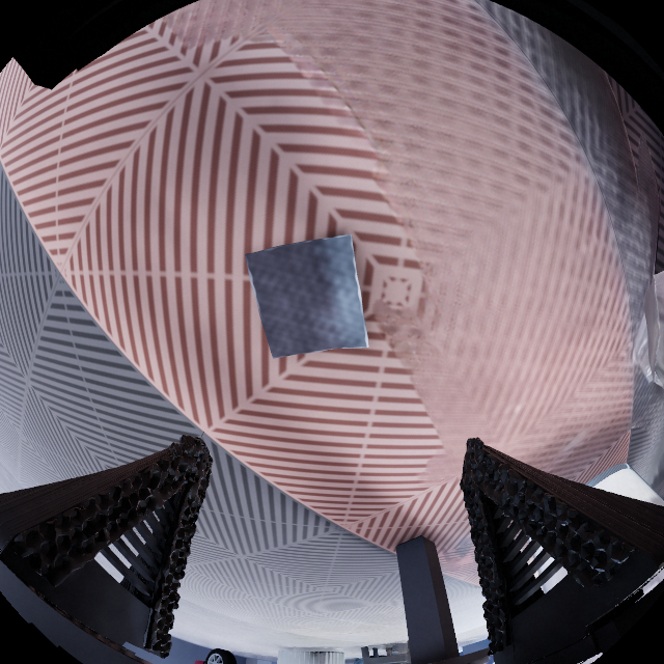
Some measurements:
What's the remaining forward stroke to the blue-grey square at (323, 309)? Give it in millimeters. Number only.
109

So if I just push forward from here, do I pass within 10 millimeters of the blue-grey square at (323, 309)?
No.

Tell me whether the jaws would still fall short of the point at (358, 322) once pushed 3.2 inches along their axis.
Yes.

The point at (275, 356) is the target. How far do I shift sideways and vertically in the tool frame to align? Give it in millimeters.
left by 44, down by 10

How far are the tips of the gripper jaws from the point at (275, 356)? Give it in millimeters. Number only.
120

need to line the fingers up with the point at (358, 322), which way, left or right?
right

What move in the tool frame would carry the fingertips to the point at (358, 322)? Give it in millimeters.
right by 13, up by 17, forward by 106

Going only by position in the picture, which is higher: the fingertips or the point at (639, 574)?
The fingertips.

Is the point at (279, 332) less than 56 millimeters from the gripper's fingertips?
No.

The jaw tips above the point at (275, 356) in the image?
No.

